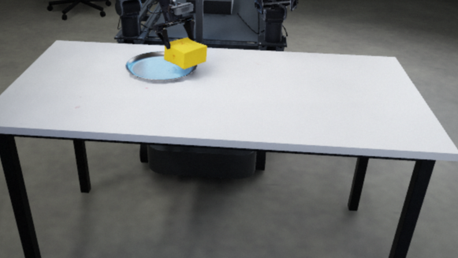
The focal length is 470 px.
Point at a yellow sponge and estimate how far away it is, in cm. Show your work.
Location: (182, 53)
Opposite edges: (170, 46), (204, 61)
Span in the image = sqrt((204 - 170)**2 + (61 - 46)**2) = 37 px
Real span ~ 13.4 cm
Distance from the camera = focal length * real span / span in the image = 470 * 13.4 / 37 = 170.2 cm
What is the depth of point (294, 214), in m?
2.171
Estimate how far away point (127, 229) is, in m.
2.056
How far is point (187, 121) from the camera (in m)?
1.406
